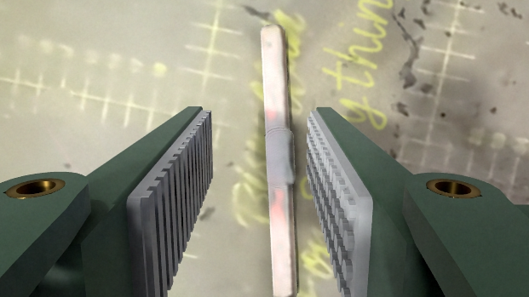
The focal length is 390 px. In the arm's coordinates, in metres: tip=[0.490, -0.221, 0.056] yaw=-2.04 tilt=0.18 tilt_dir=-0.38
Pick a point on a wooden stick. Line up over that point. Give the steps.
Wooden stick: at (277, 106)
Going straight down, the gripper lands at: (263, 132)
Error right in the picture ~ 0.006 m
Error up in the picture ~ 0.012 m
Picture right, in the arm's axes = (cos(yaw), sin(yaw)) = (cos(-2.04), sin(-2.04)) = (-0.452, -0.892)
Picture up, in the arm's axes = (-sin(yaw), cos(yaw)) = (0.892, -0.452)
Move = error right * picture right + error up * picture up = 0.006 * (-0.452, -0.892) + 0.012 * (0.892, -0.452) = (0.008, -0.011) m
Goal = tip + move = (0.490, -0.221) + (0.008, -0.011) = (0.498, -0.232) m
Distance to move = sqrt(0.008**2 + (-0.011)**2) = 0.014 m
Lined up already (within 0.02 m)? 0.014 < 0.02, so yes
